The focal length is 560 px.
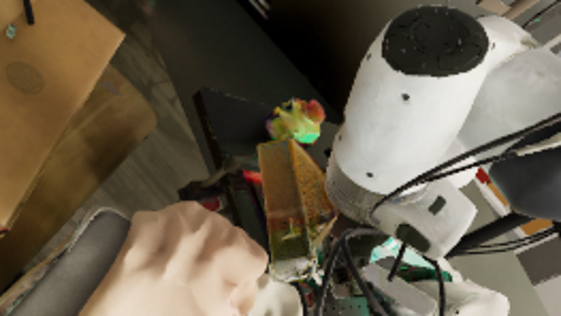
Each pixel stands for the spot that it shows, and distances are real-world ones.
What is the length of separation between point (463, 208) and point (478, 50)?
15.9 cm

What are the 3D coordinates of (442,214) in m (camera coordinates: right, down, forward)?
(0.135, 0.048, 0.488)

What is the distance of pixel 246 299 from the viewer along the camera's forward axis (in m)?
0.628

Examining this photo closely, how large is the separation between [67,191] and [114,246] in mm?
454

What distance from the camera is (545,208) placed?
42.6 centimetres

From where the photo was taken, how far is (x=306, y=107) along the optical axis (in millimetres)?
1072

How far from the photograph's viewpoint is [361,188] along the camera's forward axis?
0.472 metres

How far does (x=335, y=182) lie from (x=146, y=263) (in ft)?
0.719

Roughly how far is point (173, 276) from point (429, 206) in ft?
0.851

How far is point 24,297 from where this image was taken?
573 mm

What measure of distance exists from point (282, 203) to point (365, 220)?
7.4 centimetres

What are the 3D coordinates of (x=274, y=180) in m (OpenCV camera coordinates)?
(-0.007, 0.021, 0.522)

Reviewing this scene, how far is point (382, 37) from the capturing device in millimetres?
408

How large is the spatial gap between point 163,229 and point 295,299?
0.199m

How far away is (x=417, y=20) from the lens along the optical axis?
408 millimetres

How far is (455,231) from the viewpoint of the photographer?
0.484 meters

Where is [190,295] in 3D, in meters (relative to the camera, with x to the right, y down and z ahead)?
(-0.093, 0.144, 0.566)

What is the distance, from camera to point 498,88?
44.0 centimetres
